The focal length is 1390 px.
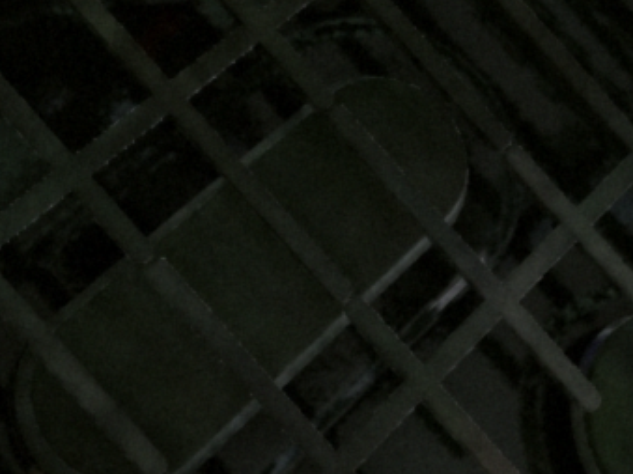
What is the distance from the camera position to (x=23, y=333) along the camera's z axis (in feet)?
1.620

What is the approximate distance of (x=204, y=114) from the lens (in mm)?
614

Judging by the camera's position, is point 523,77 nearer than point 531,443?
No

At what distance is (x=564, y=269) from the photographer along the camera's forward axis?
653 mm

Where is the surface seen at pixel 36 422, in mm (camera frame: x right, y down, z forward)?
(-106, 70, 523)

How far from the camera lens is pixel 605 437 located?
59.7 cm

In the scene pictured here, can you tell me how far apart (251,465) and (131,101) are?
166 millimetres

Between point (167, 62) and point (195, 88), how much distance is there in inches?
3.08

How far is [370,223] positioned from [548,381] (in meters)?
0.114

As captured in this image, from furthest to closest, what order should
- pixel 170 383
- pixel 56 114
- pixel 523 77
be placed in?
1. pixel 523 77
2. pixel 56 114
3. pixel 170 383

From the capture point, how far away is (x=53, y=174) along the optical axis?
20.26 inches

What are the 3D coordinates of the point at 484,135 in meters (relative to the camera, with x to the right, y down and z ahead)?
(0.070, -0.043, 0.582)

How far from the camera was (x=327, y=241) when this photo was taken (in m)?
0.580

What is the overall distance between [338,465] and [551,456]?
5.43 inches

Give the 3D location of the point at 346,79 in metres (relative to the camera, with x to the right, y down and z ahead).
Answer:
(0.013, -0.070, 0.620)

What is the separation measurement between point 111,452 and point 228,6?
18.3 cm

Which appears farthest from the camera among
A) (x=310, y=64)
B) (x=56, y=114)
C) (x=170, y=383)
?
(x=310, y=64)

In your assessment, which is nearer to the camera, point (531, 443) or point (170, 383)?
point (170, 383)

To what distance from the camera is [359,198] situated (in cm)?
59.1

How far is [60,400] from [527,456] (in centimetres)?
21.5

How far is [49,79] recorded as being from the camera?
59.6 cm

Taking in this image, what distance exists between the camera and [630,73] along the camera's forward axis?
0.674 meters
